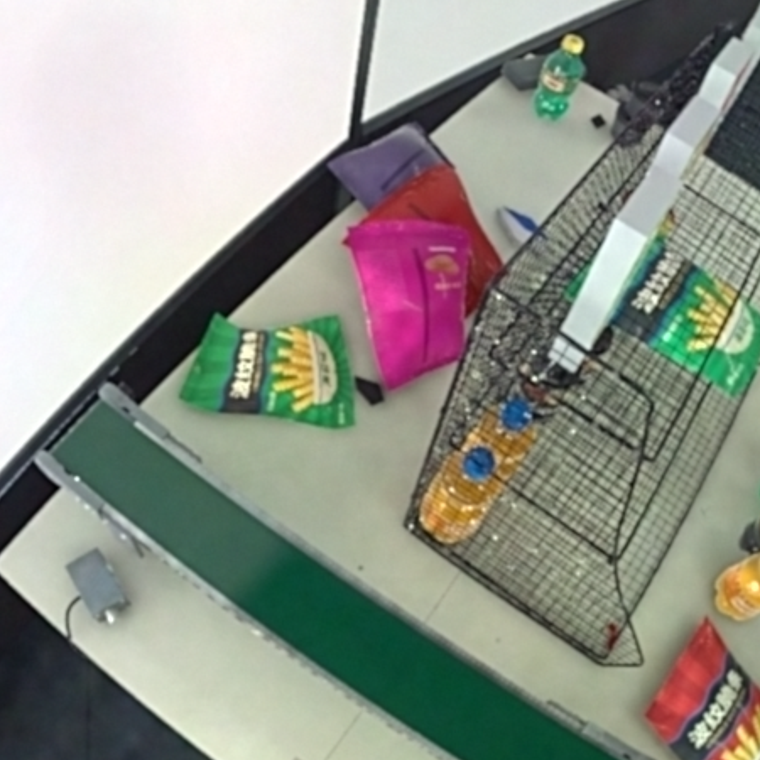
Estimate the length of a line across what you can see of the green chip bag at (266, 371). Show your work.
Physical size: about 19.1 cm
Edges: (187, 371), (351, 371)
Apparent size = 351 - 187 = 164 px
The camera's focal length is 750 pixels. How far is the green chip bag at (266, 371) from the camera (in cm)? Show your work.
Depth = focal length * physical size / apparent size = 750 * 19.1 / 164 = 87.3 cm
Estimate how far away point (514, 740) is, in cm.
64.7
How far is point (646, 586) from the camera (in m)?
0.808
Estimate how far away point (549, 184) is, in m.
1.087
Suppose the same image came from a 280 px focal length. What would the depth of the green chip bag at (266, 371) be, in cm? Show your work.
Depth = focal length * physical size / apparent size = 280 * 19.1 / 164 = 32.6 cm
